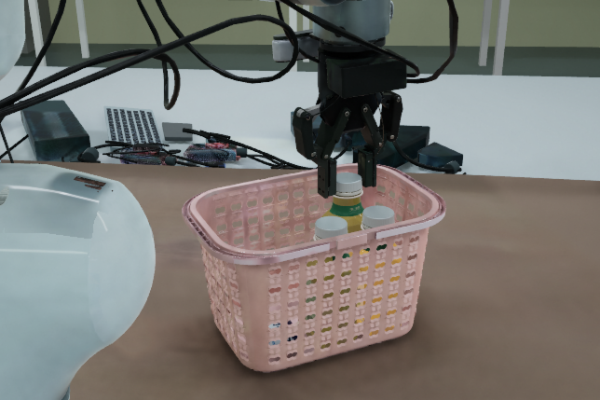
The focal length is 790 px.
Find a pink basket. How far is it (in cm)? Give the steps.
Pixel: (279, 293)
Edge pixels: (208, 290), (428, 230)
Size in pixels = sqrt((428 - 208)**2 + (290 - 230)**2) = 228 px
True size ~ 27.0 cm
Distance from the camera = focal length * true size / size in pixels = 790 * 27.0 / 228 = 93.6 cm
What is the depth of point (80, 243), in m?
0.406
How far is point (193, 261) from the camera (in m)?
1.188
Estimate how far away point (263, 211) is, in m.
1.031
